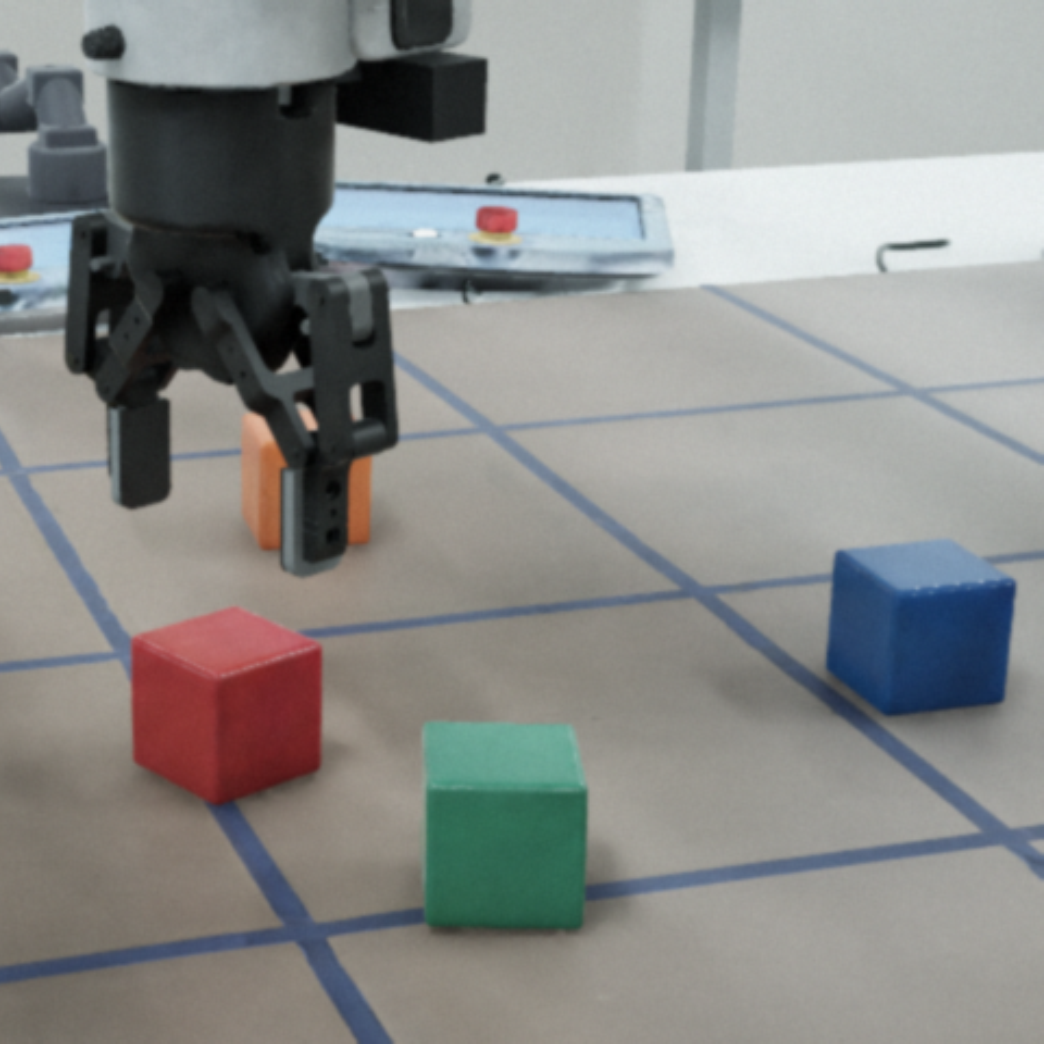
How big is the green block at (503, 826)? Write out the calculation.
Physical span: about 6.7 cm
Edges: (503, 722), (503, 928)
Span in the image = 928 - 722 = 206 px
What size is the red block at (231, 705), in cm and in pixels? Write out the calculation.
Physical span: about 6.7 cm
Edges: (130, 705), (321, 705)
Span in the image = 321 - 130 = 191 px
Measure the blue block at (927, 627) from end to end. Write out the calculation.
Physical span: about 6.8 cm
Edges: (829, 627), (1011, 627)
Span in the image = 1011 - 829 = 182 px
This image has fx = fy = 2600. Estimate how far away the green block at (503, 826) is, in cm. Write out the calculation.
Depth = focal length * physical span / span in the image = 2600 * 6.7 / 206 = 84.6 cm
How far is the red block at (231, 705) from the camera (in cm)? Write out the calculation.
Depth = focal length * physical span / span in the image = 2600 * 6.7 / 191 = 91.2 cm
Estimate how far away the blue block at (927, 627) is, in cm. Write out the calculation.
Depth = focal length * physical span / span in the image = 2600 * 6.8 / 182 = 97.1 cm
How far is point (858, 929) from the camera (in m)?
0.811
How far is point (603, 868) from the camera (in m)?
0.851
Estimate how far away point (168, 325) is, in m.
0.882
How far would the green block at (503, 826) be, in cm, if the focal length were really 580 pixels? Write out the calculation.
Depth = focal length * physical span / span in the image = 580 * 6.7 / 206 = 18.9 cm
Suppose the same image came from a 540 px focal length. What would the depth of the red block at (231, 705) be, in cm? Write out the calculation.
Depth = focal length * physical span / span in the image = 540 * 6.7 / 191 = 18.9 cm
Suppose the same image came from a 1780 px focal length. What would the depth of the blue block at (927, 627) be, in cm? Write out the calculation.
Depth = focal length * physical span / span in the image = 1780 * 6.8 / 182 = 66.5 cm
